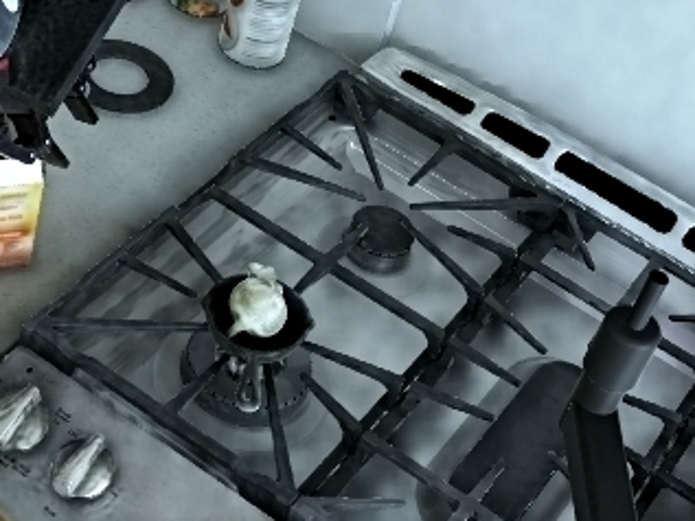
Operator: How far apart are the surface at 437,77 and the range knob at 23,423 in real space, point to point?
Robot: roughly 0.63 m
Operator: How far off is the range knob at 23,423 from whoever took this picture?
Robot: roughly 1.34 m
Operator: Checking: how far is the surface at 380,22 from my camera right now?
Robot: roughly 1.78 m
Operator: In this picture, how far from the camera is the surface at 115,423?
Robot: roughly 1.36 m
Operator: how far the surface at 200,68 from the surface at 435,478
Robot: roughly 0.59 m
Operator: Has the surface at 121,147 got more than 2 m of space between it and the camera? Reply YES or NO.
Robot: NO
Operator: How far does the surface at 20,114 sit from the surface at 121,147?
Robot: roughly 0.34 m
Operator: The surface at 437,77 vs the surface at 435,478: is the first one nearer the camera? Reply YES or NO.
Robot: NO
